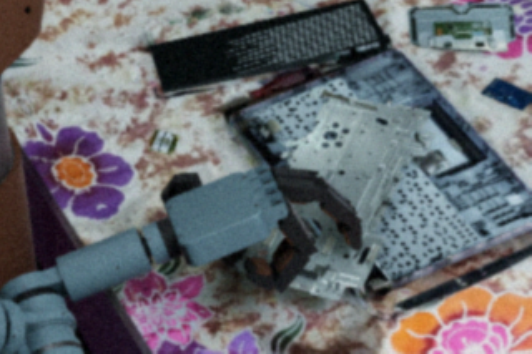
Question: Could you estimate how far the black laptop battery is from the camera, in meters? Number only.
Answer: 2.81

